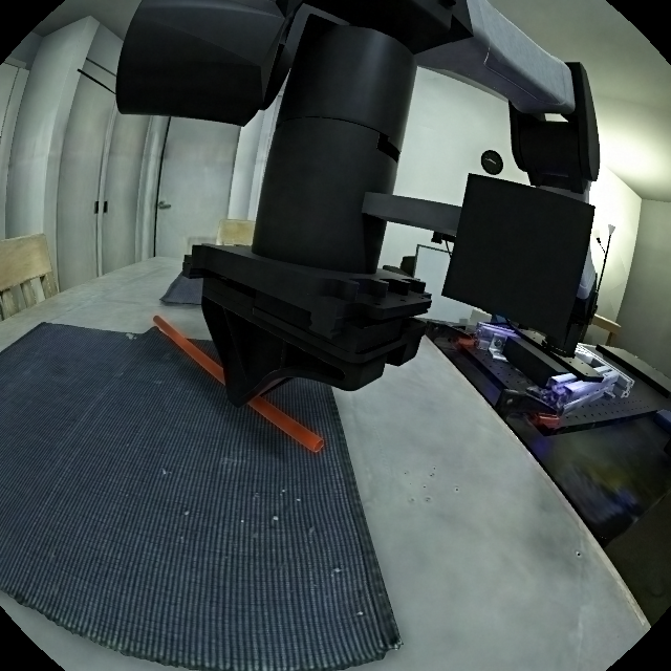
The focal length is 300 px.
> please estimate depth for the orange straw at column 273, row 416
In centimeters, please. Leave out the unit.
16.1
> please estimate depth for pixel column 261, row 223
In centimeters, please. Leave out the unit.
10.8
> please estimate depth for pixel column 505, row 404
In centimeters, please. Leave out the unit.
30.4
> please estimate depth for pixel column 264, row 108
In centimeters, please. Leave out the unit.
9.2
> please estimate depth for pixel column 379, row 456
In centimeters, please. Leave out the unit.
21.6
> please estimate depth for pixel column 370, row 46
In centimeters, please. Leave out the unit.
7.4
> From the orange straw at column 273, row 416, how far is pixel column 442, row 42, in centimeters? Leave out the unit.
23.5
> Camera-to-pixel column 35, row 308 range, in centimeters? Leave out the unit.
33.3
